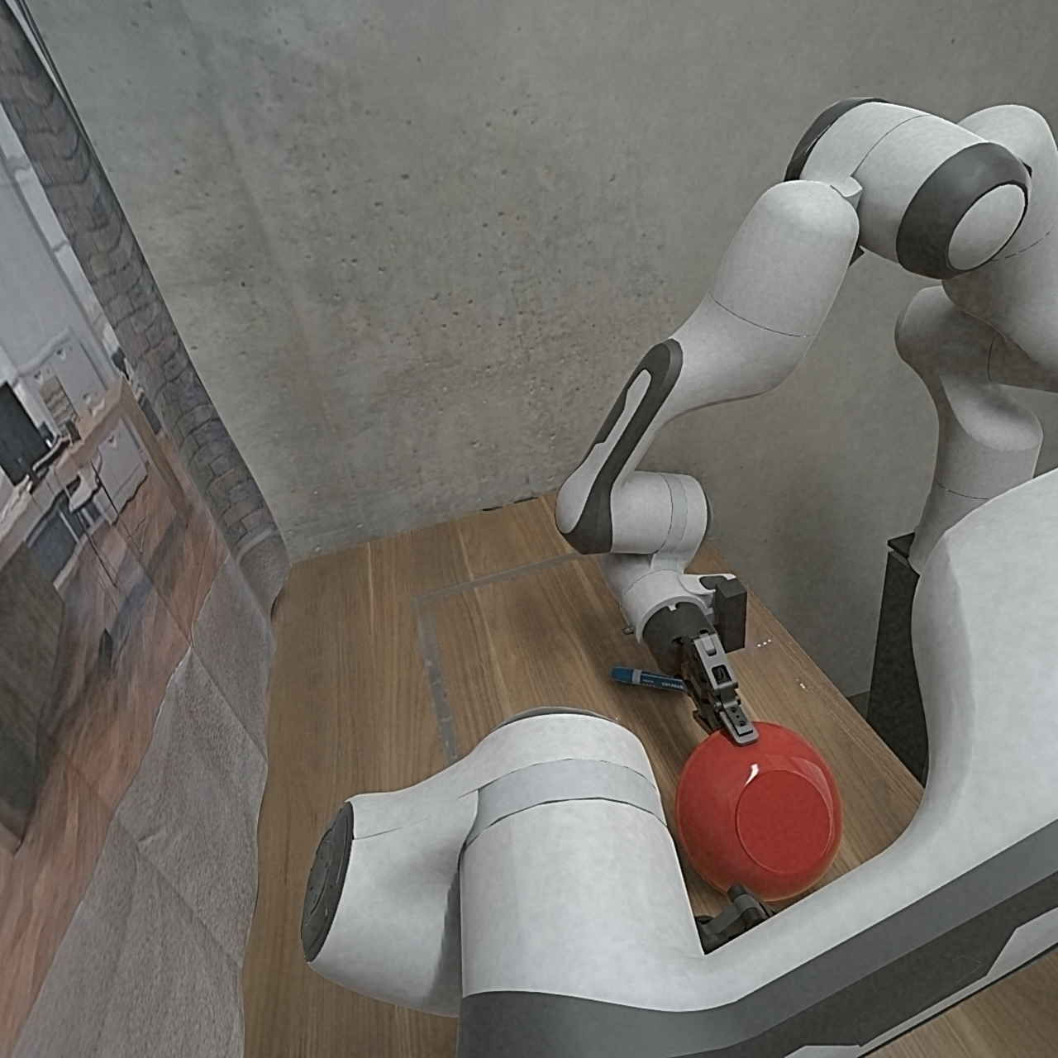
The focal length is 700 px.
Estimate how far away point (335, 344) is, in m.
1.153
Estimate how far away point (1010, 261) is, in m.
0.671
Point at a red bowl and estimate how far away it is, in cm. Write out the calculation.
Pixel: (769, 807)
Endpoints: (677, 830), (839, 796)
Apparent size = √((839 − 677)² + (830 − 796)²) = 166 px
Actual size ≈ 15.0 cm
Depth = focal length × actual size ÷ apparent size = 700 × 15.0 ÷ 166 = 63.3 cm
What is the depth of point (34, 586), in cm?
48.0
